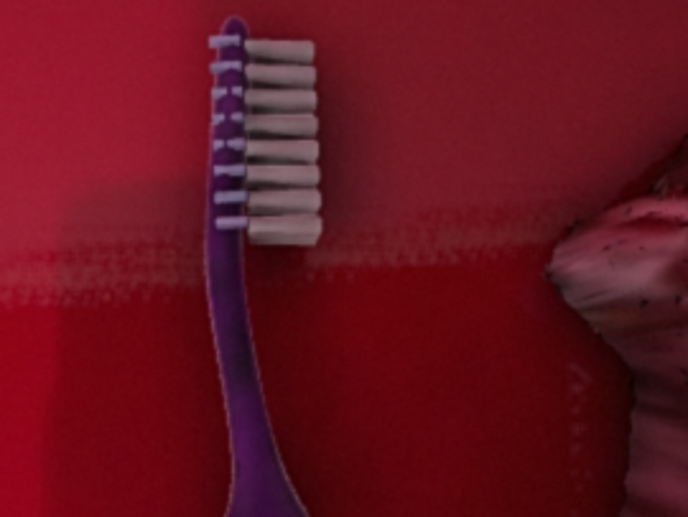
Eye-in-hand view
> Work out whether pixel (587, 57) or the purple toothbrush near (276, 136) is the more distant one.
Ranking pixel (587, 57) and the purple toothbrush near (276, 136) by depth, the farther comes out as pixel (587, 57).
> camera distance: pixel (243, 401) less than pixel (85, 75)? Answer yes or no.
yes
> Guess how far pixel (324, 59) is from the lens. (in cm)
The estimated depth of pixel (324, 59) from the camera is 11.2cm.
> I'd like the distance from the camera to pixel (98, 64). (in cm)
The depth of pixel (98, 64) is 10.7cm.
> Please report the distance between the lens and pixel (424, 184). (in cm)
Pixel (424, 184) is at a depth of 11.0cm.
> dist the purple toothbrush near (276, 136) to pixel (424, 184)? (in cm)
The 3D distance between the purple toothbrush near (276, 136) and pixel (424, 184) comes to 2.9cm.
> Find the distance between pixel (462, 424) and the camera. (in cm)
The distance between the lens and pixel (462, 424) is 10.3cm.
